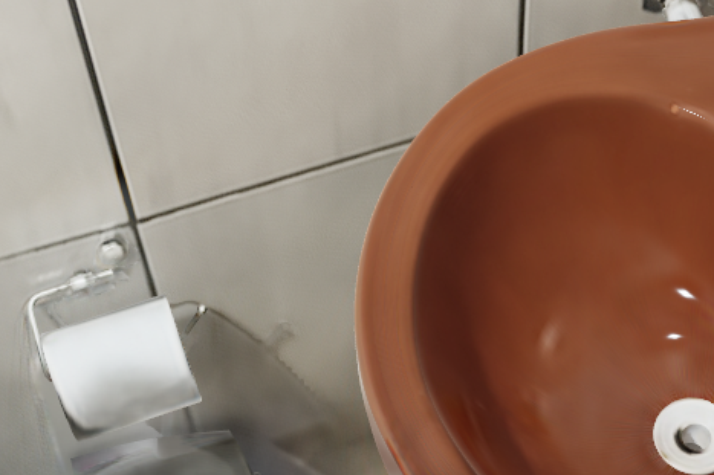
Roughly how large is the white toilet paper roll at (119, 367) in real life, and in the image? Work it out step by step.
True span ≈ 10.4 cm
Opposite edges: (55, 389), (183, 347)
Span in the image = √((183 − 55)² + (389 − 347)²) = 135 px
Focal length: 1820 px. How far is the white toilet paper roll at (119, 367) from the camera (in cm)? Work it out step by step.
Distance = focal length × true span ÷ span in the image = 1820 × 10.4 ÷ 135 = 140.2 cm
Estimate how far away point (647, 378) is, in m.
1.298
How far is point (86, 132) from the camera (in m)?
1.302
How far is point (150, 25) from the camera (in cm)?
123.1
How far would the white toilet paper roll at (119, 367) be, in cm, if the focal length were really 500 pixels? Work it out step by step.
Distance = focal length × true span ÷ span in the image = 500 × 10.4 ÷ 135 = 38.5 cm
